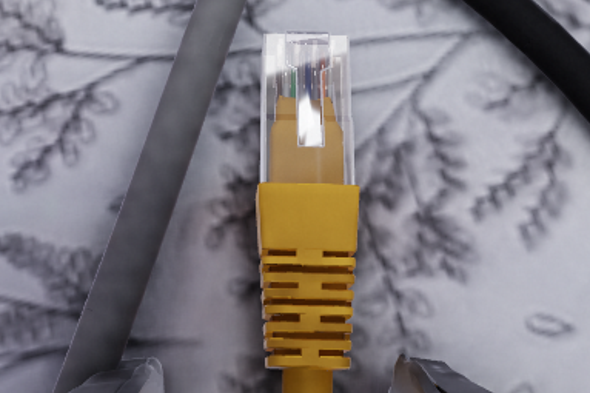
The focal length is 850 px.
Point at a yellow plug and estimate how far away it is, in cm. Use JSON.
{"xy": [324, 207], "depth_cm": 10.7}
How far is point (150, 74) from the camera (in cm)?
12.3
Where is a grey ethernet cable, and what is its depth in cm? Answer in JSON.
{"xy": [102, 332], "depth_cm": 9.6}
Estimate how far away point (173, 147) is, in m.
0.10
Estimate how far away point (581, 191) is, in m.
0.12
